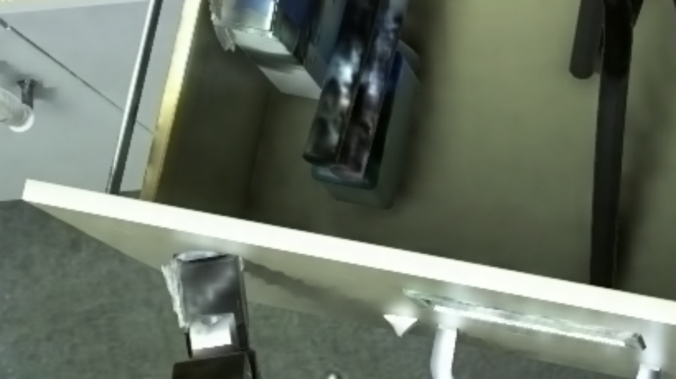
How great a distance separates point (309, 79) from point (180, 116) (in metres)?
0.120

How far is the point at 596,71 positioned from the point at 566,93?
0.66 inches

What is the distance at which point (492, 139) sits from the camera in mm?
1208

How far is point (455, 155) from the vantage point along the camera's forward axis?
1.210 metres

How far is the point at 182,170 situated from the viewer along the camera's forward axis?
1.092 meters

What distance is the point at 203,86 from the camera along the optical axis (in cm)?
110.1

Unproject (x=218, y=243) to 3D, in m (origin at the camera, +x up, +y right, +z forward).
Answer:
(-0.019, -0.043, 0.941)

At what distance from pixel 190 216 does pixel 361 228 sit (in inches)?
11.69

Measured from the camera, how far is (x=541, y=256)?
119.6 cm

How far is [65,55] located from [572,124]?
0.524 metres

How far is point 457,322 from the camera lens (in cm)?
107.6

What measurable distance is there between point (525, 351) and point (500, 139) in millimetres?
105

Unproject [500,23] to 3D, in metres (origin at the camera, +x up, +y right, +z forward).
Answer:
(0.076, 0.075, 1.215)

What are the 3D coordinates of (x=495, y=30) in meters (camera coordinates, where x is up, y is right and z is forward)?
(0.073, 0.073, 1.215)

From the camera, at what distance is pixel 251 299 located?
47.32 inches

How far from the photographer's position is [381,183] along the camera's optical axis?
1.162m

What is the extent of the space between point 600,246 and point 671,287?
0.051m

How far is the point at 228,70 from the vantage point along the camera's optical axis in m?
1.138
